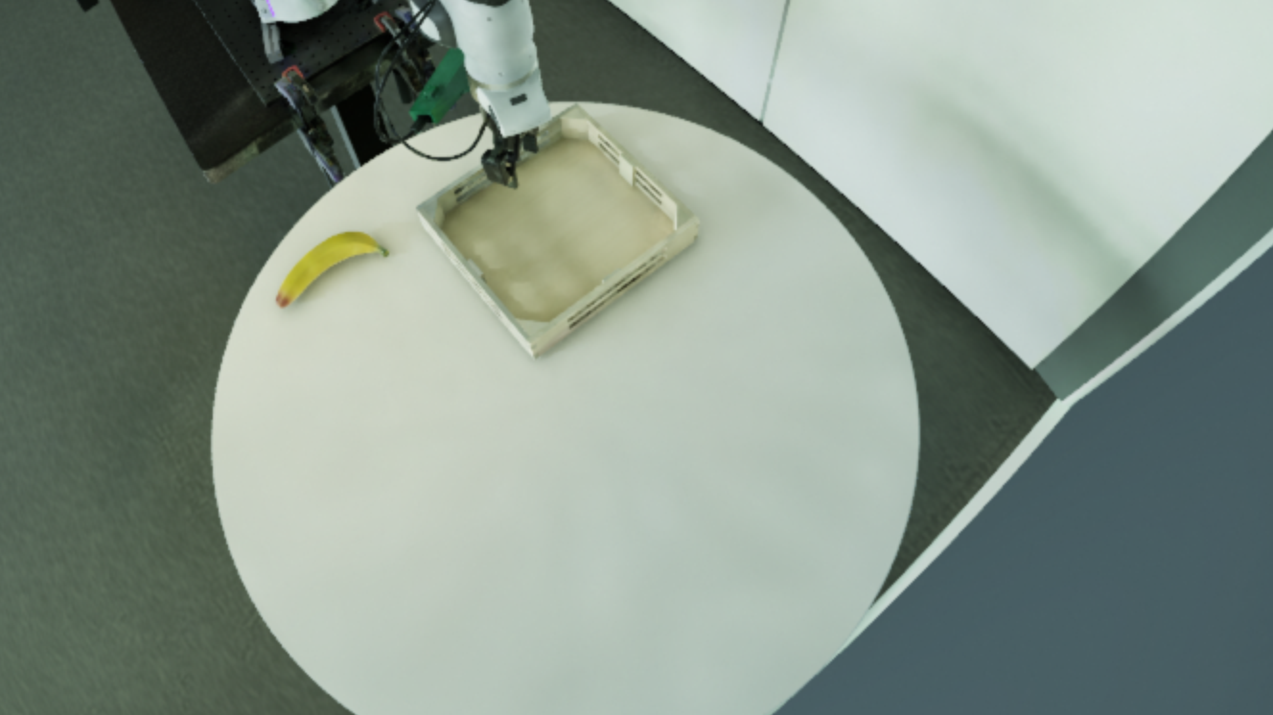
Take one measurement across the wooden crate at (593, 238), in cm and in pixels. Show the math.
Actual span ≈ 30.6 cm
Opposite edges: (472, 285), (640, 161)
Span in the image = √((640 − 472)² + (285 − 161)²) = 209 px
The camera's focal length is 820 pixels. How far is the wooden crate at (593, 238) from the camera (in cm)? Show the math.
Distance = focal length × actual span ÷ span in the image = 820 × 30.6 ÷ 209 = 120.1 cm
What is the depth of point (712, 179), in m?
1.249
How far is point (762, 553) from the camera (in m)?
0.997
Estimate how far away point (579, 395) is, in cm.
108.6
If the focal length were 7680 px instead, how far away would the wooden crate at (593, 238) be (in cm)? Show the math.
Distance = focal length × actual span ÷ span in the image = 7680 × 30.6 ÷ 209 = 1124.4 cm
